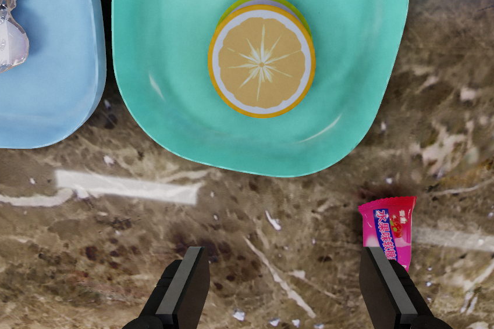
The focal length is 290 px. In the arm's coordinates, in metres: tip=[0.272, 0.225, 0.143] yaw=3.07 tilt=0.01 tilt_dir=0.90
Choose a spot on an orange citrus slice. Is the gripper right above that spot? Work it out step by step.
Orange citrus slice: at (259, 81)
Spot straight below the gripper: (283, 196)
Gap right in the picture ≈ -0.011 m
Gap up in the picture ≈ 0.074 m
Picture right, in the arm's axes = (cos(yaw), sin(yaw)) = (cos(3.07), sin(3.07)) = (-0.997, 0.072)
Picture up, in the arm's axes = (-sin(yaw), cos(yaw)) = (-0.072, -0.997)
Move = gap right × picture right + gap up × picture up = -0.011 × (-0.997, 0.072) + 0.074 × (-0.072, -0.997) = (0.006, -0.075) m
Target = tip + move = (0.272, 0.225) + (0.006, -0.075) = (0.278, 0.150) m
Length of the move = √(0.006² + (-0.075)²) = 0.075 m
Lined up (within 0.02 m)? 0.075 ≥ 0.02, so no
